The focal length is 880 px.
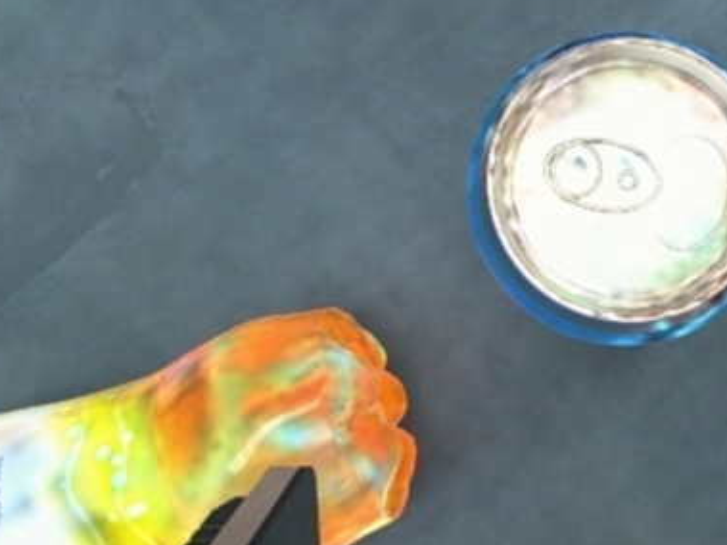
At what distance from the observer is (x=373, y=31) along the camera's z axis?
284mm

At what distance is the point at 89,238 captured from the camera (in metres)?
0.30

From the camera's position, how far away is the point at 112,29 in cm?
30.3

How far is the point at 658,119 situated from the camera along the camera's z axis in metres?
0.16

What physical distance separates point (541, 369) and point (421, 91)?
9.6 cm

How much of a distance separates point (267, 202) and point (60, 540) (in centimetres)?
11.3

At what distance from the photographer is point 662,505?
262mm

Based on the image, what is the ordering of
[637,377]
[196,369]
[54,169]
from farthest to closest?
[54,169] > [637,377] > [196,369]

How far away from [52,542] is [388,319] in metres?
0.11

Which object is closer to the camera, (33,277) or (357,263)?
(357,263)

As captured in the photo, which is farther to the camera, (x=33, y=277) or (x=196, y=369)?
(x=33, y=277)

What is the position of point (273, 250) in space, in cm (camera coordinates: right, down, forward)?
(-2.8, -0.7, 29.0)

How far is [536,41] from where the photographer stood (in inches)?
10.71

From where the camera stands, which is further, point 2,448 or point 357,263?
point 357,263

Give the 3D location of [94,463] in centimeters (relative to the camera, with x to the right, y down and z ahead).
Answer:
(-6.7, 4.8, 23.9)

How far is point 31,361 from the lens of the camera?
308mm

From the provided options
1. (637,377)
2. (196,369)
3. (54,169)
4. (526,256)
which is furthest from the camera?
(54,169)

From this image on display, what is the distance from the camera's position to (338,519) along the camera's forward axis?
0.745 ft

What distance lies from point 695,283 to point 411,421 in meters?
0.14

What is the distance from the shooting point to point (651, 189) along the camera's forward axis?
0.16 metres

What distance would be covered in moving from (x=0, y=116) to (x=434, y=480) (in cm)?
18.7

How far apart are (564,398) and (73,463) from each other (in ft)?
0.45

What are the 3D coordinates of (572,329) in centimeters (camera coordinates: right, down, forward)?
(4.1, 1.1, 17.1)
